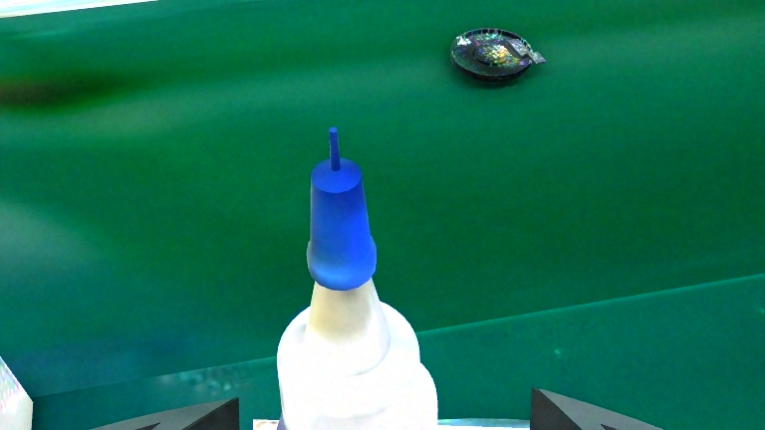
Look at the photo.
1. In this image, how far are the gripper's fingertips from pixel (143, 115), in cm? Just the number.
27.8
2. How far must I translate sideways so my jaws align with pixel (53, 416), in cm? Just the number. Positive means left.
11.4
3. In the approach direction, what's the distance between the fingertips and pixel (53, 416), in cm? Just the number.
11.9
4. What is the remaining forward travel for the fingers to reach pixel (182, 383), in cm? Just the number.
12.9
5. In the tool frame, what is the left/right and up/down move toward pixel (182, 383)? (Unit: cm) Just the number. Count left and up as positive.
(7.2, -5.0)
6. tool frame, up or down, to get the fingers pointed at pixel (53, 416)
down
